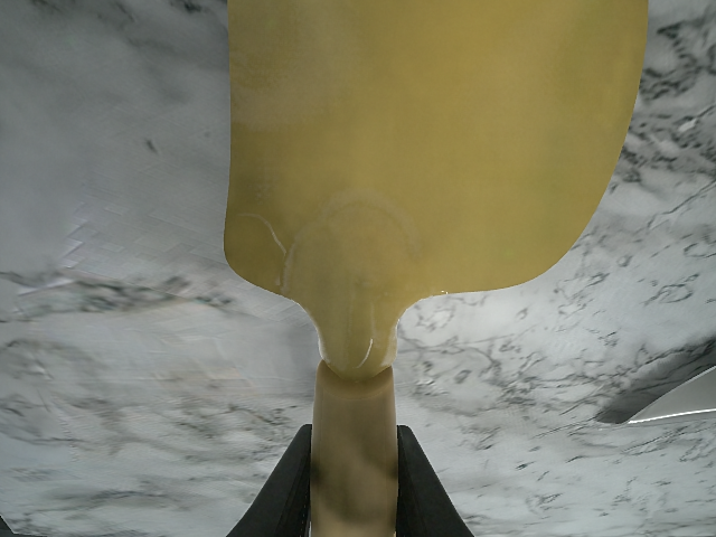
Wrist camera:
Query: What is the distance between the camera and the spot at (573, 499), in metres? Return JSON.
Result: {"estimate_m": 0.176}
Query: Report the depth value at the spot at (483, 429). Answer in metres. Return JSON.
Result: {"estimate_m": 0.152}
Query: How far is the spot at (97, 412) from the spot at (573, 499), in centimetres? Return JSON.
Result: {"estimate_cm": 28.0}
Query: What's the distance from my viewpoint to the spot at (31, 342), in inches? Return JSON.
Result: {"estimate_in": 5.4}
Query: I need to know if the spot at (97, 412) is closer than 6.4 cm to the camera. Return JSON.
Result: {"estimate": false}
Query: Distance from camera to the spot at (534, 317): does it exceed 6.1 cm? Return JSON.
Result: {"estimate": true}
